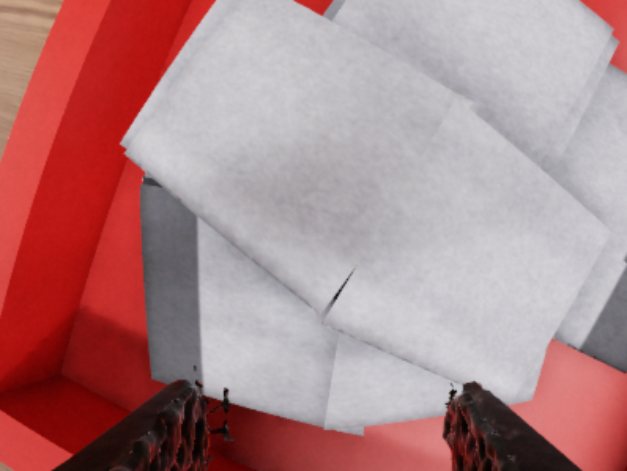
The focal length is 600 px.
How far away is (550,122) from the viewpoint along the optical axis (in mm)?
204

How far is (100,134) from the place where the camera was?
9.14 inches

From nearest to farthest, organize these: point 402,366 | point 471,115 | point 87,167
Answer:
point 471,115 → point 402,366 → point 87,167

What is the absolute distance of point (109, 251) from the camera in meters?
0.262

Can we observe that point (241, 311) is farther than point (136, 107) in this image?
No

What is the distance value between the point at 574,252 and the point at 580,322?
0.037m

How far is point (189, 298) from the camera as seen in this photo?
0.671 feet

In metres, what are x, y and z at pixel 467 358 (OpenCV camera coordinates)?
(0.052, 0.043, 0.197)

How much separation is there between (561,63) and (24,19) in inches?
10.49

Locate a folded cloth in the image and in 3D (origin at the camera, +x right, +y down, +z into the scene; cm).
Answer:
[377,205], at (1.9, -0.9, 17.3)

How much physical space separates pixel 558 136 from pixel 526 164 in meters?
0.037

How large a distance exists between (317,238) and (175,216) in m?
0.052

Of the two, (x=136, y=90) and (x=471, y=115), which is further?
(x=136, y=90)

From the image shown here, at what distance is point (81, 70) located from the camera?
0.203 meters

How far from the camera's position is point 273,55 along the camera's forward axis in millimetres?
191

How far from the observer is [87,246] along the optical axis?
0.254 m

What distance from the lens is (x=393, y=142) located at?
6.87 inches

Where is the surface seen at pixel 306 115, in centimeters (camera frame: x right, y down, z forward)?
(-0.2, -3.7, 18.4)
